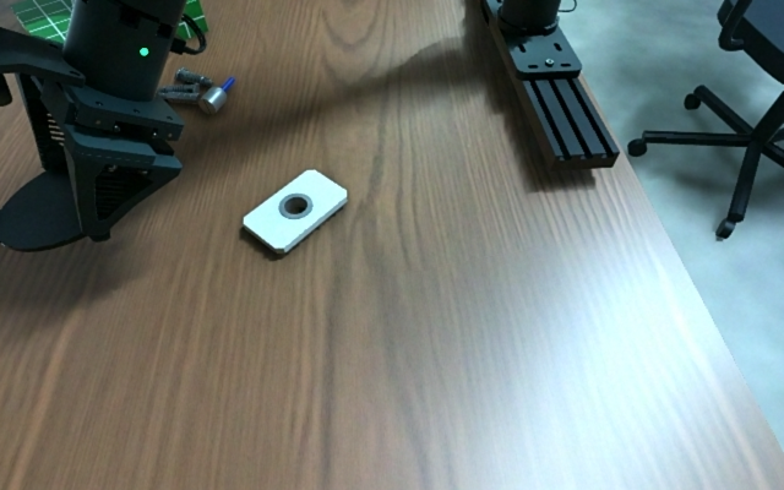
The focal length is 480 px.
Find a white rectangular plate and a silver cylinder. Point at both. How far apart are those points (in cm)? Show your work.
White rectangular plate: at (266, 219), depth ≈ 41.5 cm
Silver cylinder: at (211, 105), depth ≈ 50.9 cm
Gap across the image ≈ 15.1 cm
Depth gap = 50.9 - 41.5 = 9.4 cm
Distance = √(gap across the image² + depth gap²) = √(15.1² + 9.4²) = 17.8 cm
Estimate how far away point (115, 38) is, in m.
0.29
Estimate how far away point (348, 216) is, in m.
0.44
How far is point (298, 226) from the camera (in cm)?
41.1
